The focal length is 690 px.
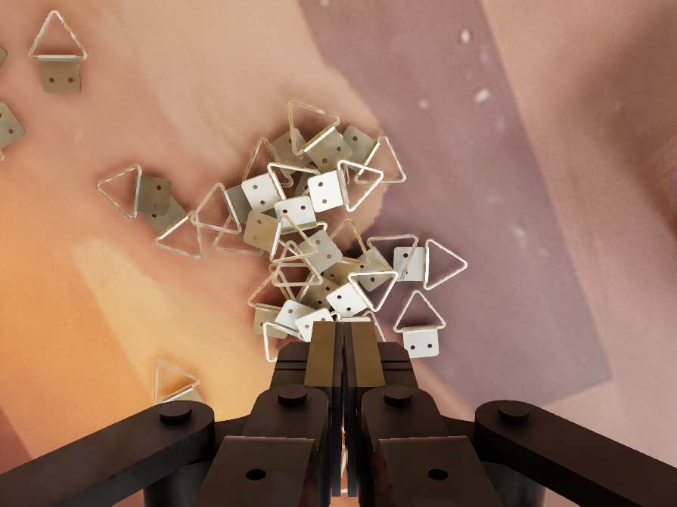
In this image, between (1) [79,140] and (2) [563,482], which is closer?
(2) [563,482]

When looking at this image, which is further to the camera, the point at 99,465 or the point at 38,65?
the point at 38,65

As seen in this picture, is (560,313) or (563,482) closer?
(563,482)

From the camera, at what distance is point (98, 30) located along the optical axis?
0.855 ft

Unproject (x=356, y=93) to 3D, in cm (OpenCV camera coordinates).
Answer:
(0.7, -6.2, 26.6)

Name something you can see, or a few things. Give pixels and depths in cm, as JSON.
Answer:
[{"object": "triangular metal fastener", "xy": [190, 390], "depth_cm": 29.6}]

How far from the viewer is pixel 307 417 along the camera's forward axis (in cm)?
10.9

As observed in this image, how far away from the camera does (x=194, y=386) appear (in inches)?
11.66

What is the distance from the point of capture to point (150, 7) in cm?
25.8

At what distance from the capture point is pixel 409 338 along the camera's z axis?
0.953 ft

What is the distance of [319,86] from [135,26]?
7.3 cm

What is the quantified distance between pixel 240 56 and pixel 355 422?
17.9cm

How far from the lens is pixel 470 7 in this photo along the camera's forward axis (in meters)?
0.257

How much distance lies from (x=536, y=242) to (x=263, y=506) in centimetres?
22.5

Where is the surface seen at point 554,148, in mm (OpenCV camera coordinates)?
(85, -41, 271)

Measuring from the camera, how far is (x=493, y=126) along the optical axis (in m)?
0.269

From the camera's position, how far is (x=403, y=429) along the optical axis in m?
0.105

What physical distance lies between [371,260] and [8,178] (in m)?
0.149
